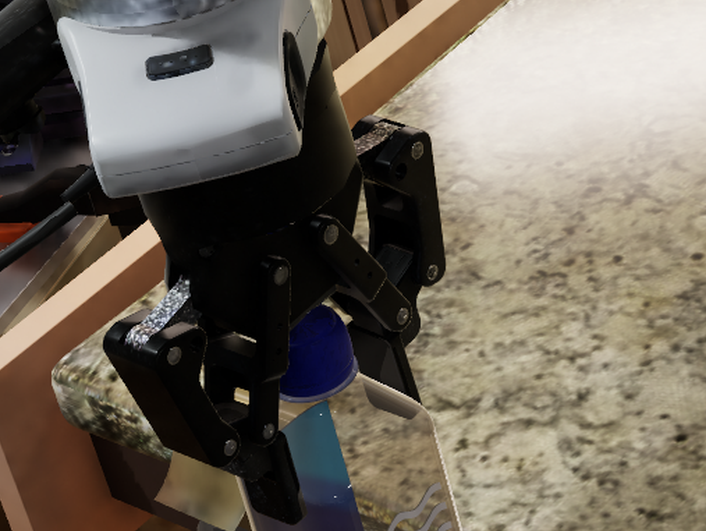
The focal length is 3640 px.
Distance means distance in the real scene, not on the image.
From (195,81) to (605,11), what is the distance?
544mm

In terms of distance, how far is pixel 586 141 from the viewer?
155.7cm

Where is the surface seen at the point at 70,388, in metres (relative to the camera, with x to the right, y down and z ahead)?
(-0.117, 0.051, 1.508)

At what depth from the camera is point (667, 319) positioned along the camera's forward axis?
56.67 inches

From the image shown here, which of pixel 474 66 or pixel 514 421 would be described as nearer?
pixel 514 421

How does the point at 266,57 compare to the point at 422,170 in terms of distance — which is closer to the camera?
the point at 266,57

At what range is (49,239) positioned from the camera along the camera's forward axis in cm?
173.5

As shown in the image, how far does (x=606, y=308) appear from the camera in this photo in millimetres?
1455

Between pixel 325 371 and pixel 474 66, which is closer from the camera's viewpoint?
pixel 325 371

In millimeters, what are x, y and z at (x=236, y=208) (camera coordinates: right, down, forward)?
(-38, -19, 1186)

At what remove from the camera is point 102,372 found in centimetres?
150.4

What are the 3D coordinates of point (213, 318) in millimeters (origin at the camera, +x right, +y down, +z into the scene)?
(-47, 18, 1218)

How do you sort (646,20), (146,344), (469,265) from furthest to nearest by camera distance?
(646,20), (469,265), (146,344)

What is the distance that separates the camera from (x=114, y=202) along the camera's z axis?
1.714 m

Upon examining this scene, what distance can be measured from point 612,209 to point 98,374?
8.79 inches

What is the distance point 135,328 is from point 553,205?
357mm

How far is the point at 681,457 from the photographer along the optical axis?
1367mm

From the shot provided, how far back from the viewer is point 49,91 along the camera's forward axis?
1792 mm

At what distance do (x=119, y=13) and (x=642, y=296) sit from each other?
1.252 ft

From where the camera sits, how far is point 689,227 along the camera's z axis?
148.7 centimetres

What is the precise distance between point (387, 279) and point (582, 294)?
215mm

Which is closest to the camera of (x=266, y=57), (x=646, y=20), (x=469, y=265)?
(x=266, y=57)

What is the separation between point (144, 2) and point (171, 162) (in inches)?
2.15
